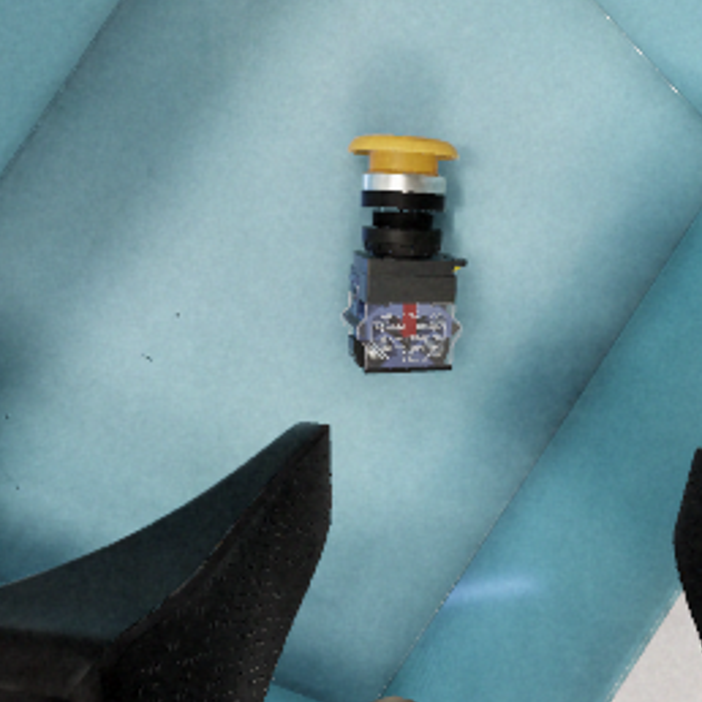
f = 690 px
The range from the camera to the yellow button @ (x=398, y=316) is 23.7 centimetres.
In camera coordinates, the spot at (x=545, y=6) has a depth of 26.0 centimetres.
The spot at (x=469, y=55) sits 25.8 centimetres from the camera.
Along the camera's viewing axis, the spot at (x=540, y=512) is 26.7 centimetres out.
